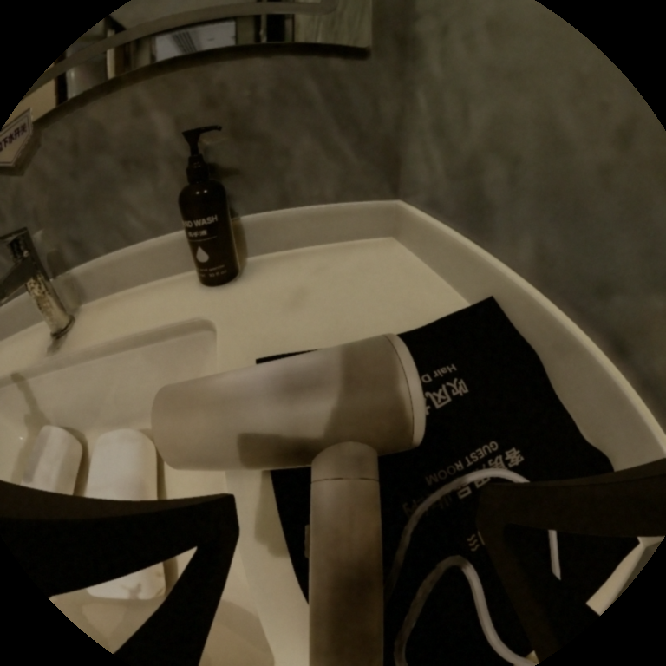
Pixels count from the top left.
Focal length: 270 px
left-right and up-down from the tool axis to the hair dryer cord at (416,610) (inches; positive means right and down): (1.2, 3.0)
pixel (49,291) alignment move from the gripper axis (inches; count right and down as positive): (-15.7, -4.7)
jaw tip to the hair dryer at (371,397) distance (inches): 2.6
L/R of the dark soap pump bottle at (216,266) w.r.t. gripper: left
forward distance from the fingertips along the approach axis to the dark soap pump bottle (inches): 8.8
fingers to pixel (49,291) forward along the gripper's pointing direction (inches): 5.9
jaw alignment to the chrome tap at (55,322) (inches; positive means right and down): (-15.9, -3.2)
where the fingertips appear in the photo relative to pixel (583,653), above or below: above
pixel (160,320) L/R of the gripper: left
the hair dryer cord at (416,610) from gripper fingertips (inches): 3.4
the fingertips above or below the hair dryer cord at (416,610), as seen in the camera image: above
